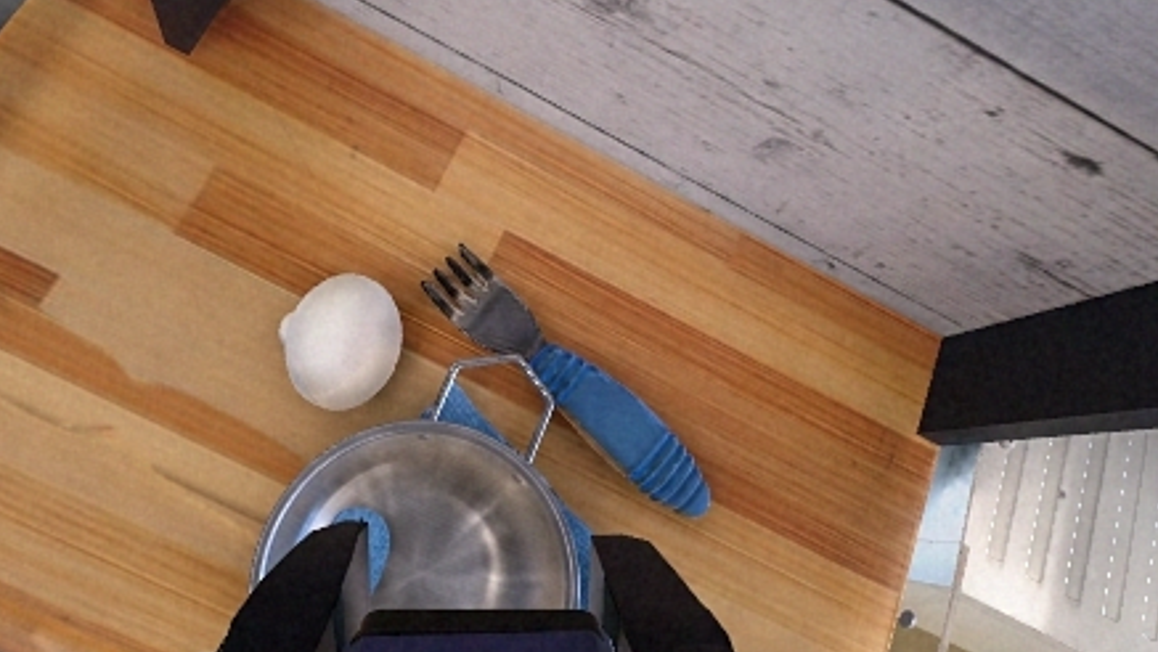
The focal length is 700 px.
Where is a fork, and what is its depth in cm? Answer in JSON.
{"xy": [586, 385], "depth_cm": 25.4}
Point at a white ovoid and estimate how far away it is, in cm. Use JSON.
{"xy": [329, 359], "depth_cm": 21.7}
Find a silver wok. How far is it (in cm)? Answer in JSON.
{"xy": [414, 473], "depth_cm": 24.0}
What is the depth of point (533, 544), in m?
0.235
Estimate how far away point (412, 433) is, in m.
0.220
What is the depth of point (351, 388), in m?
0.225
